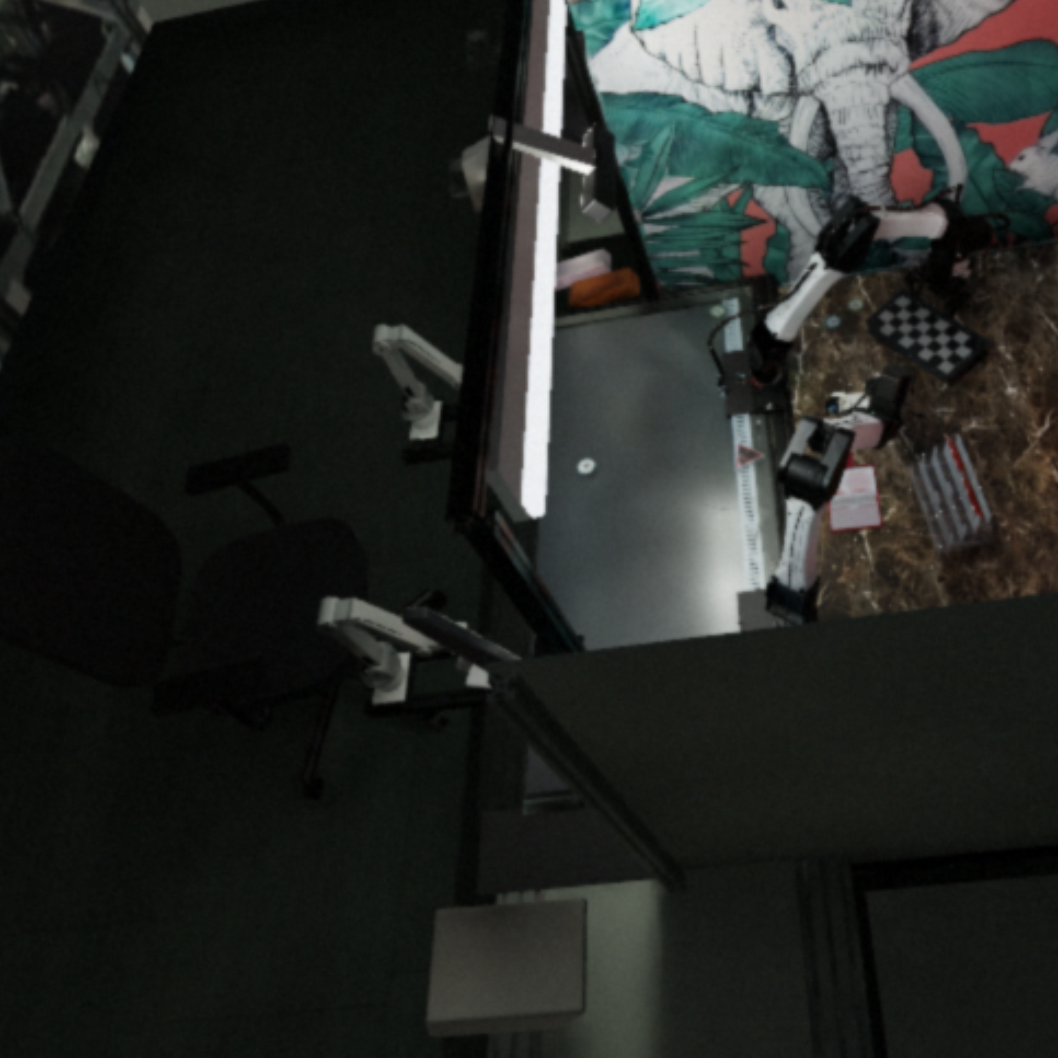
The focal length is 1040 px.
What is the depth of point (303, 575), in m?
2.622
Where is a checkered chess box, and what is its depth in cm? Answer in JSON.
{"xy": [903, 312], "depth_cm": 232.6}
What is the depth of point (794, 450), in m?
1.740
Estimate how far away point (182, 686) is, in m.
2.248
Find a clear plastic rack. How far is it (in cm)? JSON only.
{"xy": [949, 491], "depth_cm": 201.8}
